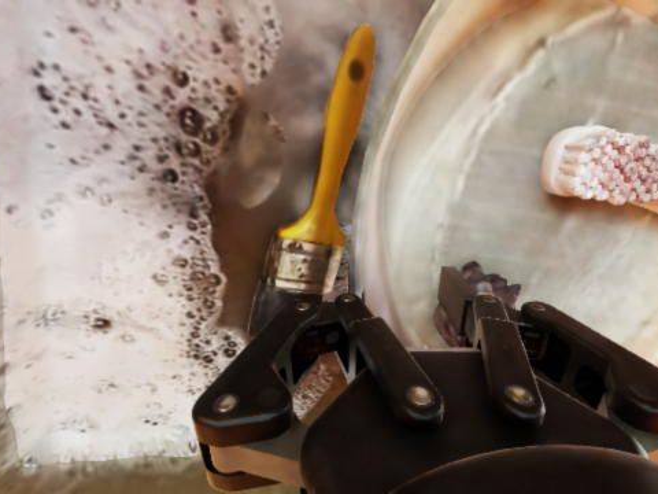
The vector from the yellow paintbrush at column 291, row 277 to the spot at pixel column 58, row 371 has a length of 18.0 cm.
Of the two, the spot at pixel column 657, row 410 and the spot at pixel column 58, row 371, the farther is the spot at pixel column 58, row 371.
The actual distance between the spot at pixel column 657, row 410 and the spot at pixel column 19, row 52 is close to 28.6 cm.
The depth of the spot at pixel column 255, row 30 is 17.2 cm.
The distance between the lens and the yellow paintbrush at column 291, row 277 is 21.5 cm.
